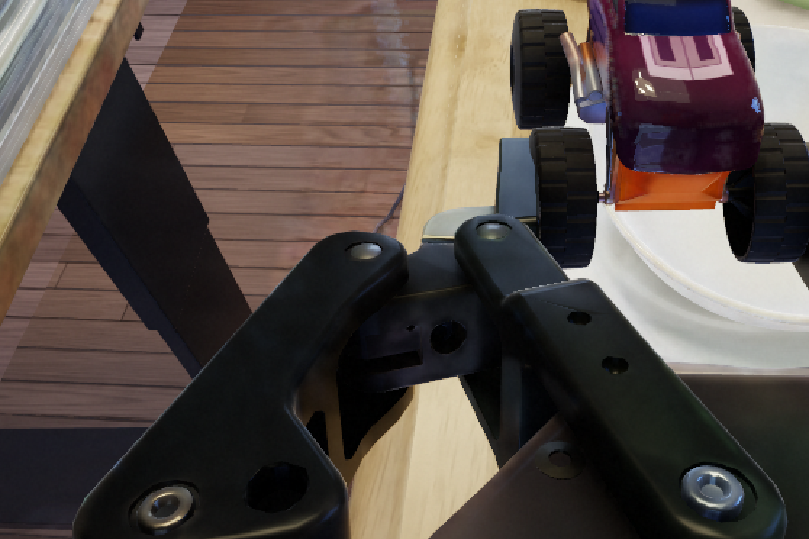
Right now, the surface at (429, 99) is 0.233 metres from the gripper tips.
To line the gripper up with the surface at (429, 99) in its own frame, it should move 0.066 metres left and 0.059 metres down.
